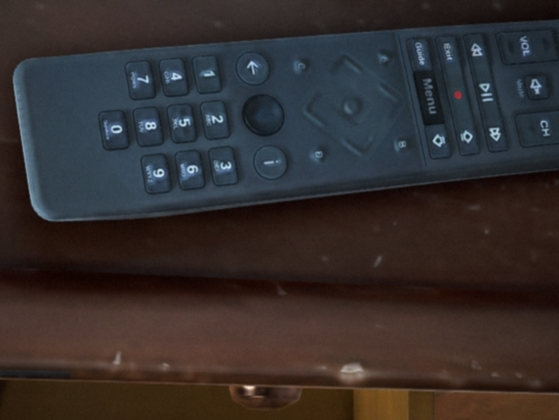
depth of the dark gray remote at (274, 106)
[mm] Answer: 358 mm.
What's the camera's distance to the spot at (191, 22) in mm? Answer: 383 mm.
What's the straight distance from the dark gray remote at (274, 106) over to the spot at (402, 187) in mm? Answer: 54 mm.
For this image, determine the depth of the spot at (493, 84). [mm] Answer: 379 mm.
Estimate how far from the lens the spot at (47, 203) is. [mm] Answer: 334 mm.
